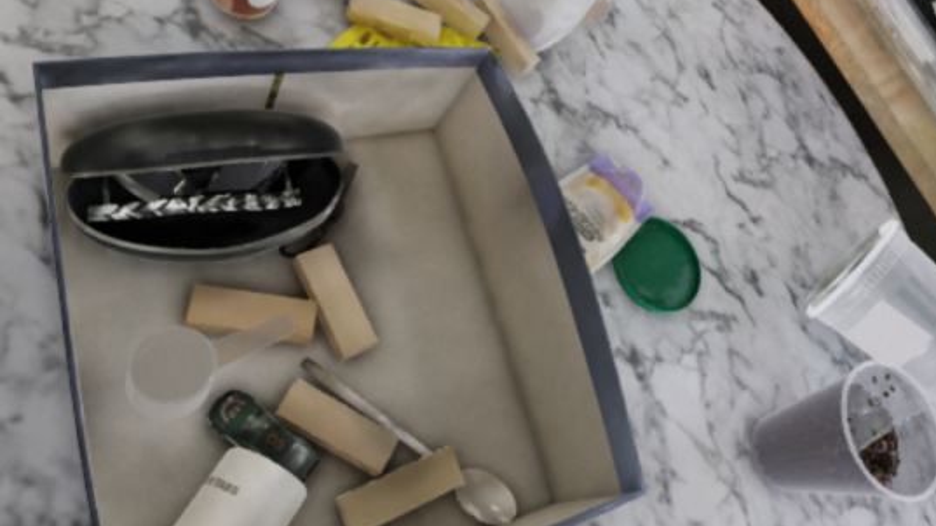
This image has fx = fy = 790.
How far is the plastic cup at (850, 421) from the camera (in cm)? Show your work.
Physical size ≈ 9.4 cm
Edges: (844, 494), (855, 367)
Size in pixels = sqrt((855 - 844)^2 + (494 - 367)^2) = 127 px
Distance = focal length * physical size / size in pixels = 790 * 9.4 / 127 = 58.5 cm
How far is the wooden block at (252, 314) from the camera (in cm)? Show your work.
Physical size ≈ 7.5 cm
Edges: (188, 305), (313, 323)
Size in pixels = sqrt((313 - 188)^2 + (323 - 305)^2) = 126 px
Distance = focal length * physical size / size in pixels = 790 * 7.5 / 126 = 47.0 cm
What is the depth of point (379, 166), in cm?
59.7
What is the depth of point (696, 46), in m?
0.831
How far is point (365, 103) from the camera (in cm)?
55.6
